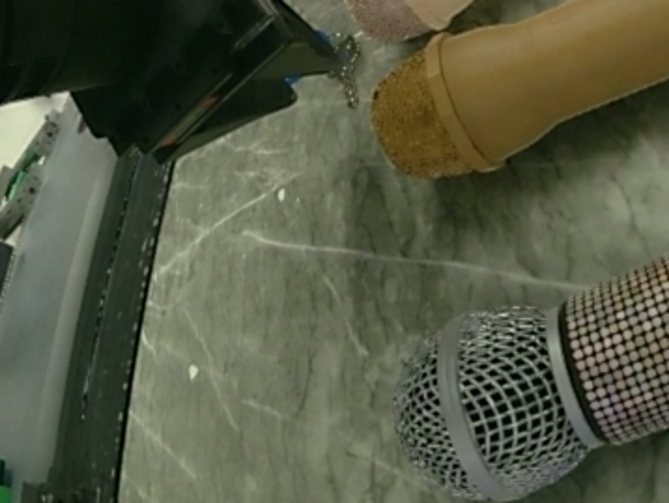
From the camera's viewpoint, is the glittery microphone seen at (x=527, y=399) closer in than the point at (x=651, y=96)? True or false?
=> true
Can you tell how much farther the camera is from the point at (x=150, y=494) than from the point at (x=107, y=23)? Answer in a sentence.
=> From the viewpoint, the point at (x=150, y=494) is farther than the point at (x=107, y=23) by approximately 14.5 cm.
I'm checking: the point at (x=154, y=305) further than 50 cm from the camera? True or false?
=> false
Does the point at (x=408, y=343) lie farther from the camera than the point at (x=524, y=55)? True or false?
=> true
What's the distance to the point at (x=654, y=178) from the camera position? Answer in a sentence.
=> The distance between the lens and the point at (x=654, y=178) is 14.5 cm.
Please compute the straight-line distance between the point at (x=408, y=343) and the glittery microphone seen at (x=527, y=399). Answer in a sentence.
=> The estimated distance from the glittery microphone seen at (x=527, y=399) to the point at (x=408, y=343) is 8.4 cm.
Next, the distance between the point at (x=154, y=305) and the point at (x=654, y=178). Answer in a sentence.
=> The 3D distance between the point at (x=154, y=305) and the point at (x=654, y=178) comes to 29.9 cm.
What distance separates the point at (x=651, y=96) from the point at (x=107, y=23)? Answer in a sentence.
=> The distance of the point at (x=651, y=96) from the point at (x=107, y=23) is about 16.9 cm.
